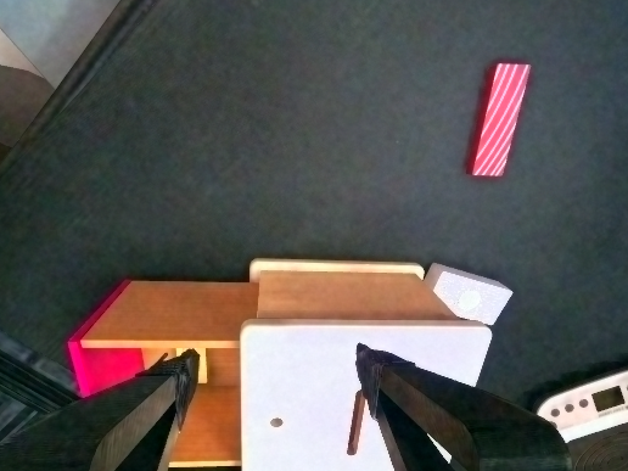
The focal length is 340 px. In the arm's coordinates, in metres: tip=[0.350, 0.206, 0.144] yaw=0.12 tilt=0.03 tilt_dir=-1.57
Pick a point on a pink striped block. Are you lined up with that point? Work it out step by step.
Pink striped block: pixel (506, 91)
Going straight down, the gripper lands at: (273, 240)
Offset right in the picture: about 0.164 m
Offset up in the picture: about 0.116 m
Picture right, in the arm's axes = (cos(yaw), sin(yaw)) = (cos(0.12), sin(0.12)) = (0.993, 0.120)
Picture up, in the arm's axes = (-sin(yaw), cos(yaw)) = (-0.120, 0.993)
Move = offset right * picture right + offset up * picture up = 0.164 * (0.993, 0.120) + 0.116 * (-0.120, 0.993) = (0.149, 0.135) m
Target = tip + move = (0.350, 0.206) + (0.149, 0.135) = (0.499, 0.341) m
Distance to move = sqrt(0.149^2 + 0.135^2) = 0.201 m
Lined up (within 0.02 m)? 0.201 >= 0.02, so no
